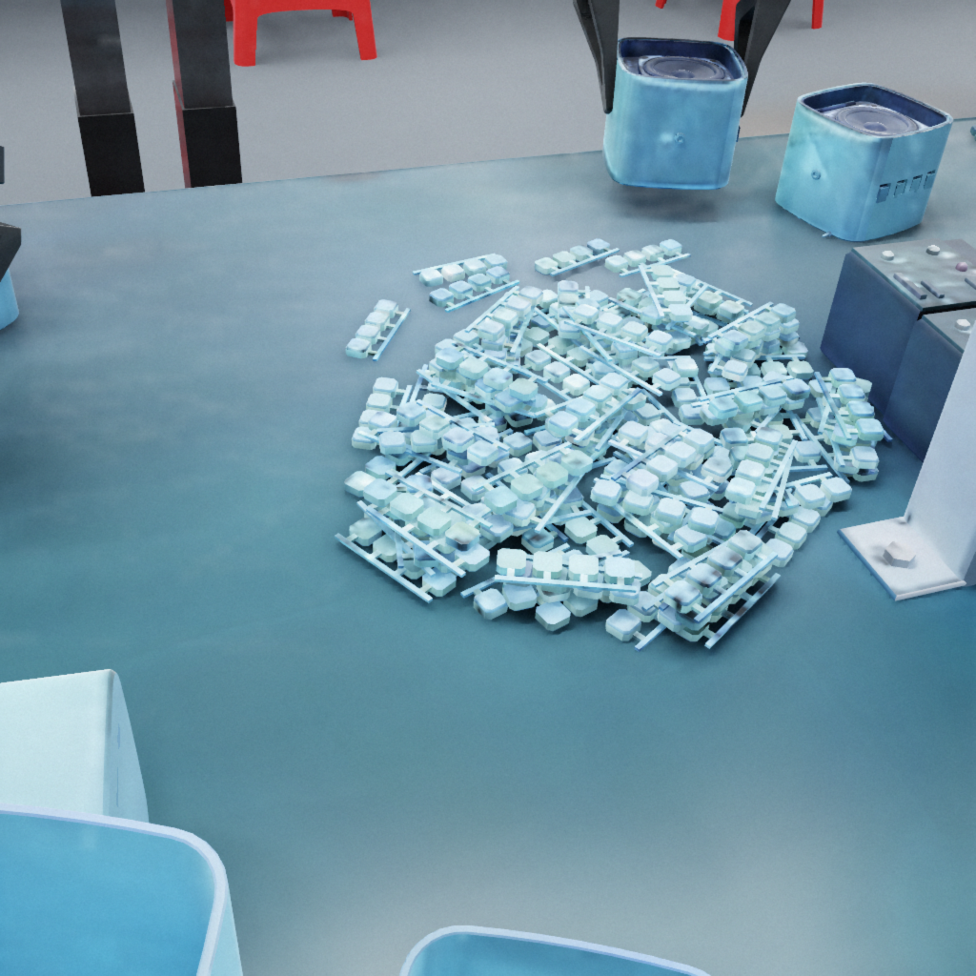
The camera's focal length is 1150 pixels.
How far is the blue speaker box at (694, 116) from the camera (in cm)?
65.2
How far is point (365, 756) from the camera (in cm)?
37.2
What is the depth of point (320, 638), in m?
0.411
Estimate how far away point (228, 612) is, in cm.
41.8
